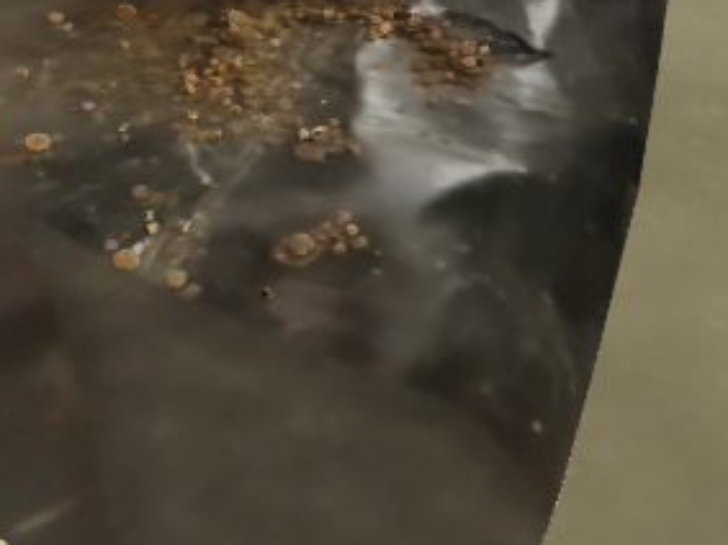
Quick check: how far is the point at (294, 476) from the point at (163, 464), in millimetres?
Answer:
38
Quick check: how far is the point at (176, 50) from the point at (297, 392), in millimetres?
Answer:
225
Quick check: how far is the point at (9, 379) from the point at (68, 446), in millimetres?
Answer:
35
Could you estimate how far the point at (297, 392) is from the camera, in millimetres?
Answer:
338
